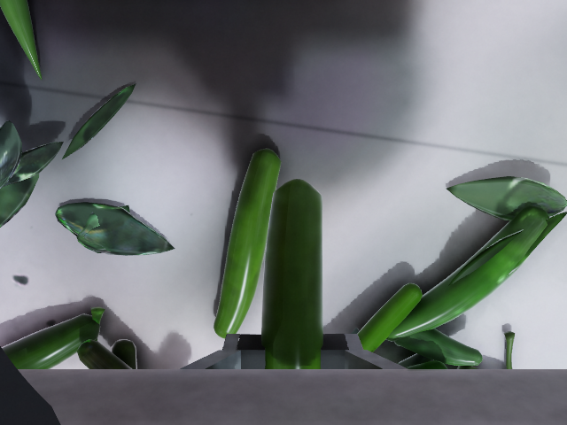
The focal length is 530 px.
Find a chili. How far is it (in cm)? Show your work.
Location: (457, 299)
Opposite edges: (409, 335), (548, 216)
Span in the image = √((548 - 409)² + (335 - 216)²) = 183 px
True span ≈ 10.2 cm
Distance from the camera = focal length × true span / span in the image = 530 × 10.2 / 183 = 29.5 cm
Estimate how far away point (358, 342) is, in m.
0.19
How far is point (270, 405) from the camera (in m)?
0.13
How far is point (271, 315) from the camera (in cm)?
17.7
